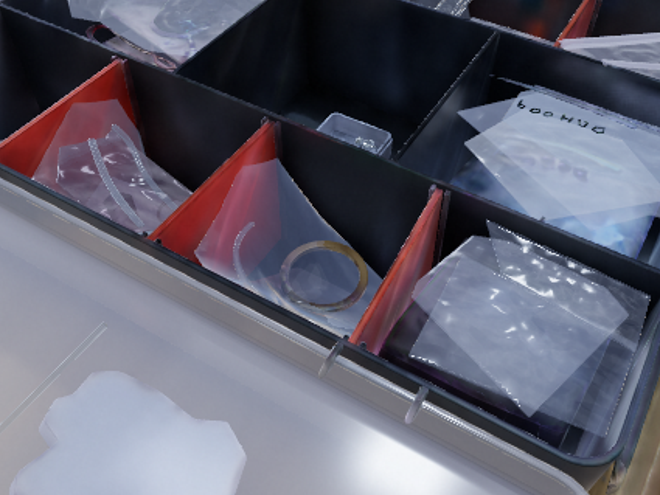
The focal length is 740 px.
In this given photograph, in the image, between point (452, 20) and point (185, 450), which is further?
point (452, 20)

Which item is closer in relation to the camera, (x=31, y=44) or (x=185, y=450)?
(x=185, y=450)

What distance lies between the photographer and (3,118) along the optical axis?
0.252 meters

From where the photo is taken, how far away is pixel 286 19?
0.826 feet

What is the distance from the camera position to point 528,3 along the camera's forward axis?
27.1cm

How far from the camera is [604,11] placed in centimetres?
25.8

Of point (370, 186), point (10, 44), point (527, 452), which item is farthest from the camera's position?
point (10, 44)

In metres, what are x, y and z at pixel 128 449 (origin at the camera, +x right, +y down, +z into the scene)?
(-0.040, 0.039, 0.148)

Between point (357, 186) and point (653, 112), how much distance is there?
0.094 m

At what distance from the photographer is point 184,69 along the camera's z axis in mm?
213

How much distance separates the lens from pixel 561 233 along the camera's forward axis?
171 mm

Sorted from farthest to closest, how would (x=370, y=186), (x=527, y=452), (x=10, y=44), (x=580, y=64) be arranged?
(x=10, y=44)
(x=580, y=64)
(x=370, y=186)
(x=527, y=452)

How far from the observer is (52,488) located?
5.63 inches

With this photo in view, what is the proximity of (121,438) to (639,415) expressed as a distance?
0.335 ft

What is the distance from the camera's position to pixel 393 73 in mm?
260

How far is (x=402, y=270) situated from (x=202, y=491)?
0.064 meters

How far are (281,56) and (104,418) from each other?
15.1cm

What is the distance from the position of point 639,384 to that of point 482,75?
0.380 ft

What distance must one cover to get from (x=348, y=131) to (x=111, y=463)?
0.151 metres

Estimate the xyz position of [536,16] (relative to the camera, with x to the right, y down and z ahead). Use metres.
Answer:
(0.078, -0.088, 0.273)

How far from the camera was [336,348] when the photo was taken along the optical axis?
15.0 cm

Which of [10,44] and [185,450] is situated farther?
[10,44]

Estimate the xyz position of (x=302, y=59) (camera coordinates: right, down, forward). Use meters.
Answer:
(-0.011, -0.071, 0.274)
